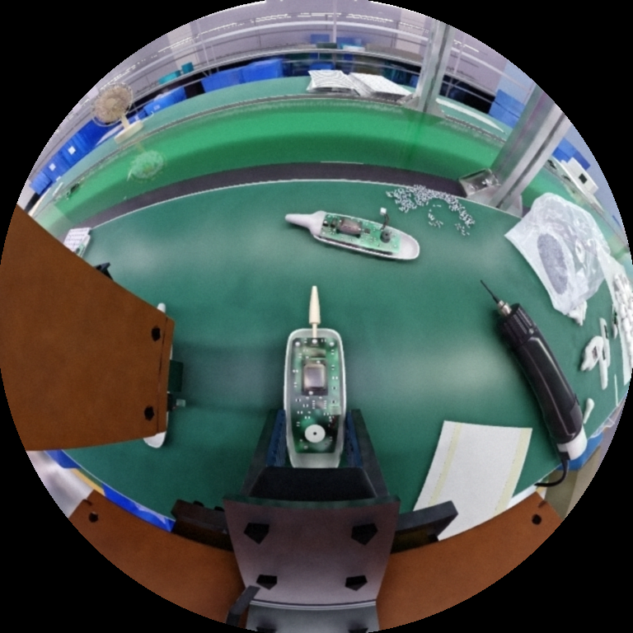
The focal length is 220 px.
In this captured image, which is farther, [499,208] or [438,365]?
[499,208]

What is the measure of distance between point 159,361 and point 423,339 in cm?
16.7

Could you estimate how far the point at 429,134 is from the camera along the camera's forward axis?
0.872 feet

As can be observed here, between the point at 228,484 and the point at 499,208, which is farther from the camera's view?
the point at 499,208

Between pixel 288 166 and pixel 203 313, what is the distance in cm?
19.6

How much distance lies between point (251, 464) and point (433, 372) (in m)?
0.139

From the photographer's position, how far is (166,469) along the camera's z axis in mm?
124

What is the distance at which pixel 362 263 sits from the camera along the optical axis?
0.177 meters

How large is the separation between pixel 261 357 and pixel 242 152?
0.912 feet

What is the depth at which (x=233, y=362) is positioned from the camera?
153mm

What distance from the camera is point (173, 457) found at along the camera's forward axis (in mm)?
128

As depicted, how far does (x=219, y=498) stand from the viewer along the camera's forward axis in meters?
0.119

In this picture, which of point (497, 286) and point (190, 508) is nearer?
point (190, 508)

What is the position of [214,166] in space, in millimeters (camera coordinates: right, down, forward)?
(-138, -203, 230)

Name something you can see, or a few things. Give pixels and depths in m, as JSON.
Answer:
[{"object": "clear plastic bag", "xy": [550, 253], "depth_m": 0.149}, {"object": "black electric screwdriver", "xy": [543, 376], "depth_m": 0.114}, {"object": "translucent housing", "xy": [321, 419], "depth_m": 0.116}]

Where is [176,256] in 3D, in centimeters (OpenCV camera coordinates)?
(-13.9, -5.9, 18.4)

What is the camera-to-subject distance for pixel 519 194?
171 mm

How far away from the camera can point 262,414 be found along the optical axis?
14.2 centimetres
